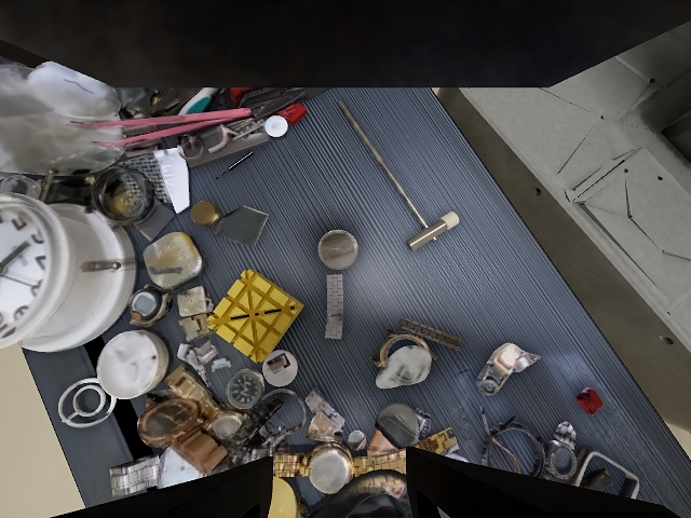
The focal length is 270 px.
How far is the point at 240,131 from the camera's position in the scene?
0.756 ft

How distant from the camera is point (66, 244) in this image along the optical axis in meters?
0.170

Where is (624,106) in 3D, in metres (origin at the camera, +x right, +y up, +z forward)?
(0.265, 0.145, 0.254)

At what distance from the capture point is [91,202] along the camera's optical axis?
21.2cm

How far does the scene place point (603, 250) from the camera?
0.236 metres

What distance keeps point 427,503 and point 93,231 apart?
0.899ft

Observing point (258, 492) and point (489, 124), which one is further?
point (489, 124)

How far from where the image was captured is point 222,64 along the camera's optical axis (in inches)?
0.82

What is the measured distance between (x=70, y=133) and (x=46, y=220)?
6.8 centimetres

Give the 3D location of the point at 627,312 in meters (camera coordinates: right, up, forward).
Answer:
(0.268, -0.051, 0.253)

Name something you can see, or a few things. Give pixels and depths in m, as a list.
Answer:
- white round cylinder [133, 366]: 0.195 m
- yellow holder block [272, 309]: 0.200 m
- brown oval watch case [163, 421]: 0.182 m
- round grey disc [342, 245]: 0.213 m

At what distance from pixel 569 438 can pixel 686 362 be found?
0.145 m

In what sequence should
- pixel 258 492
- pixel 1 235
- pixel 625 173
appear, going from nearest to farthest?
pixel 258 492, pixel 1 235, pixel 625 173

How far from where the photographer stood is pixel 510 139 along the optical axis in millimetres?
249

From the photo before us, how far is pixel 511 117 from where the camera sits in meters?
0.253

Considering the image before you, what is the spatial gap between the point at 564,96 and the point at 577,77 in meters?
0.025

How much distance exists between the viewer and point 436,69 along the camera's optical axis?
2.2cm

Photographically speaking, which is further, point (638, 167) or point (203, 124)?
point (638, 167)
